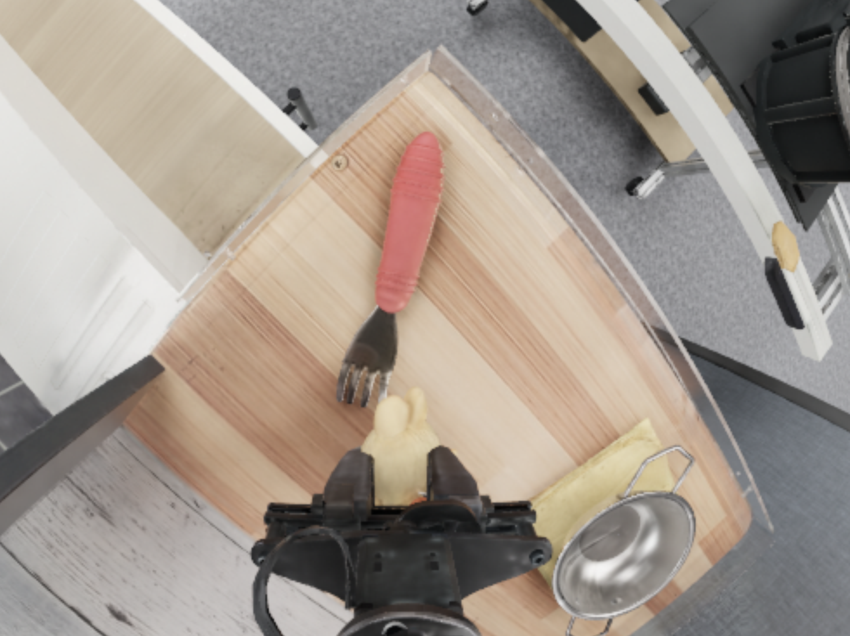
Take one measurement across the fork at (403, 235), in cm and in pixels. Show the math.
Real span ≈ 12.4 cm
Edges: (364, 381), (432, 133)
Span in pixels = √((432 − 364)² + (381 − 133)²) = 257 px
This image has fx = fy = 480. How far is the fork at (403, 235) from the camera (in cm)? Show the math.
Depth = focal length × real span / span in pixels = 480 × 12.4 / 257 = 23.2 cm
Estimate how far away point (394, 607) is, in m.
0.10
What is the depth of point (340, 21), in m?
0.70
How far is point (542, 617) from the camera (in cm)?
28.9
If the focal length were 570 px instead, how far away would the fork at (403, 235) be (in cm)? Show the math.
Depth = focal length × real span / span in pixels = 570 × 12.4 / 257 = 27.5 cm
